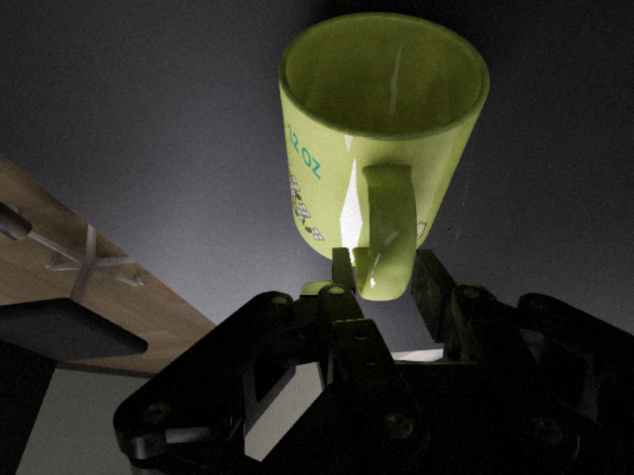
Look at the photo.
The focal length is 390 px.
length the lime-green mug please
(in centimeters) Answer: 12
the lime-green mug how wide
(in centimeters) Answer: 8
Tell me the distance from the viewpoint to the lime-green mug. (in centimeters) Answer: 15
